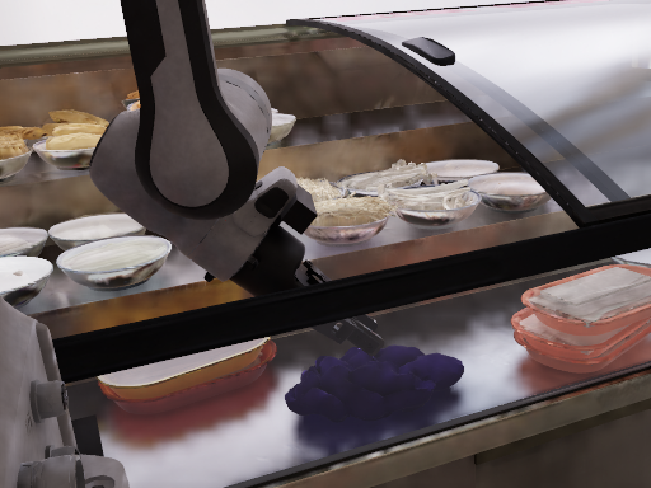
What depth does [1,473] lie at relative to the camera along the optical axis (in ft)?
0.76

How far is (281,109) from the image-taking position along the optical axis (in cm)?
145.4

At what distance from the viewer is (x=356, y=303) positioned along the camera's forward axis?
0.64 metres

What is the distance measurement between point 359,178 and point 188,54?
0.63 meters

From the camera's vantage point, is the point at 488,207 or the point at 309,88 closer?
the point at 488,207

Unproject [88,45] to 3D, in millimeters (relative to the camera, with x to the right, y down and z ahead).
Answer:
(-427, -359, 1310)

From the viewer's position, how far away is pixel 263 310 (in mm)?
612

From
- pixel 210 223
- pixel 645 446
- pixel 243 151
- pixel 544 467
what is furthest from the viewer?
pixel 645 446

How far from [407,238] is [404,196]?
0.07 metres

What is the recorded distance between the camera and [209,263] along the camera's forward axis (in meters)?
0.71

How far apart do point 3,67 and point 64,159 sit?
12.95 inches

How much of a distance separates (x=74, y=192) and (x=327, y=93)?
1.960 feet

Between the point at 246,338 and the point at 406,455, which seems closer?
the point at 246,338

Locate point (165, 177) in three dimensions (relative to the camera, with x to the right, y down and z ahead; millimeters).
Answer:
(-126, -53, 576)

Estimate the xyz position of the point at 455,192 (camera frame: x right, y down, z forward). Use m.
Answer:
(0.191, -0.076, 1.066)

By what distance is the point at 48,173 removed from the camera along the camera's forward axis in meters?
1.11

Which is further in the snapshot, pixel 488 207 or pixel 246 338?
pixel 488 207

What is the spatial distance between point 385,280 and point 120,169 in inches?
10.42

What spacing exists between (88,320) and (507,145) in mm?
533

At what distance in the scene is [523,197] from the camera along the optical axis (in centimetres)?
105.3

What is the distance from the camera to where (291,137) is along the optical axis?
126.5 cm

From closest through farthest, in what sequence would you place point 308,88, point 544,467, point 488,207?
point 544,467
point 488,207
point 308,88

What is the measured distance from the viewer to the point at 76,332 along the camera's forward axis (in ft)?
2.83
